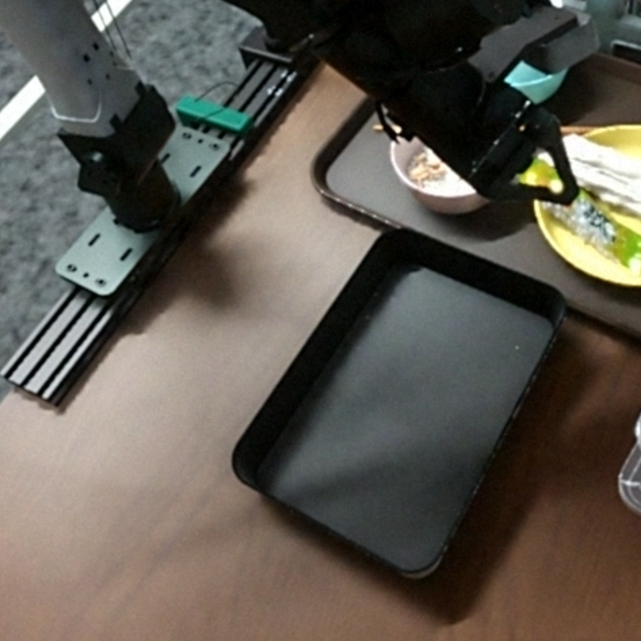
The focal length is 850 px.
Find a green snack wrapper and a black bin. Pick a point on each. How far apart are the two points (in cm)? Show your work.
Green snack wrapper: at (577, 217), depth ≈ 78.5 cm
Black bin: at (324, 450), depth ≈ 70.7 cm
Gap across the image ≈ 30.1 cm
Depth gap = 78.5 - 70.7 = 7.8 cm
Straight-line distance = √(gap across the image² + depth gap²) = √(30.1² + 7.8²) = 31.1 cm
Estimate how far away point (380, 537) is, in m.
0.661
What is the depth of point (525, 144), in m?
0.537
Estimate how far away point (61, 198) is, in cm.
192.6
